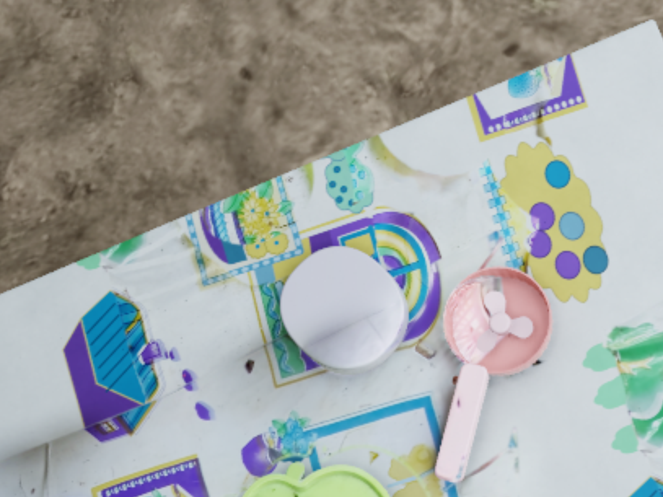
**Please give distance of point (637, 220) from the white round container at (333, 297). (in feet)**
About 1.0 ft.

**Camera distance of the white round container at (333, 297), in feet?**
About 9.1 ft.

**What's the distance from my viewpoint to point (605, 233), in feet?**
About 9.0 ft.

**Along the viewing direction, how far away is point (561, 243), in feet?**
About 9.0 ft.

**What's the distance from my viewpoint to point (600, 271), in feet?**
About 9.0 ft.

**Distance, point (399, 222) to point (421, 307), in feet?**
About 0.3 ft.

